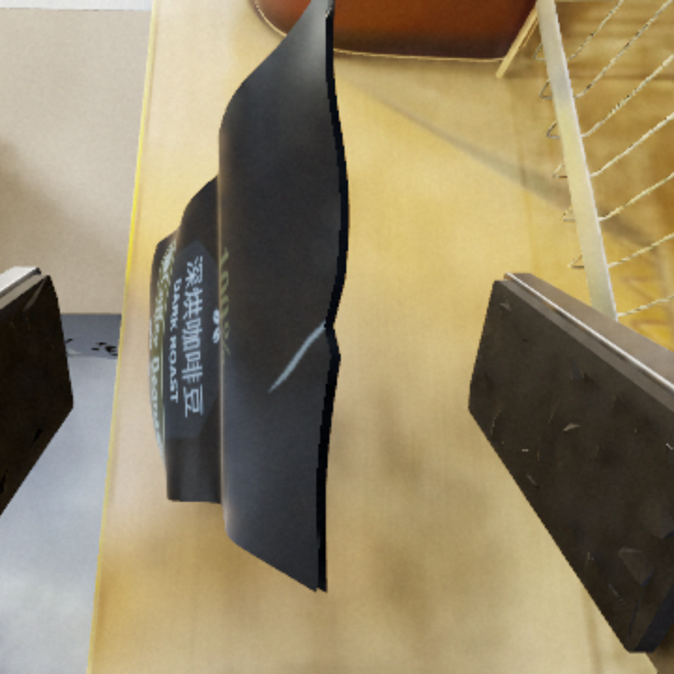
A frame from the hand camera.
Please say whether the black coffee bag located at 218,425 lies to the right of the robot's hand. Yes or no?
no
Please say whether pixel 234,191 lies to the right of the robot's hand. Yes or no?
no
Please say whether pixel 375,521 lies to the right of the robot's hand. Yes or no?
yes
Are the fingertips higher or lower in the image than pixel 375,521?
higher
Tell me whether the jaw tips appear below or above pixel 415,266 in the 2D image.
below
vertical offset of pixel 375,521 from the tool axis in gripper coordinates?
down by 0.176m
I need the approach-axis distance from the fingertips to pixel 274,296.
0.034m
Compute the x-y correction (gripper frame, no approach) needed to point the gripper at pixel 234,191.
left by 0.011m, then up by 0.014m
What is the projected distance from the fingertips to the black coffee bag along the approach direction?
0.062m
